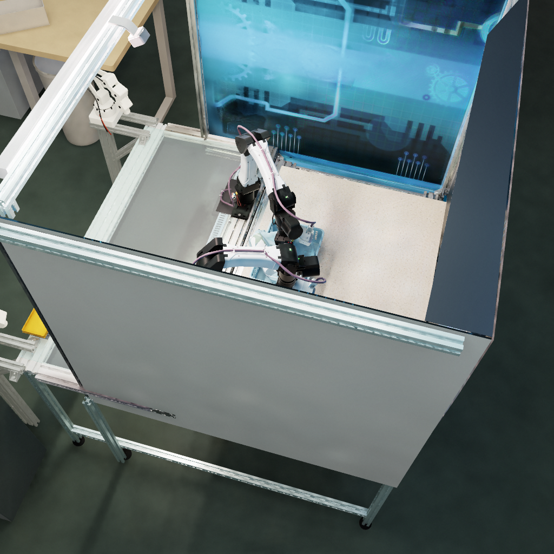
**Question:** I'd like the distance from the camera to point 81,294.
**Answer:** 157 cm

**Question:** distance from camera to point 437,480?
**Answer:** 277 cm

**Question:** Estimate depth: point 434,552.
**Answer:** 261 cm

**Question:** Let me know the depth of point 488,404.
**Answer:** 297 cm

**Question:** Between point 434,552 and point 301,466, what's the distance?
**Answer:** 64 cm

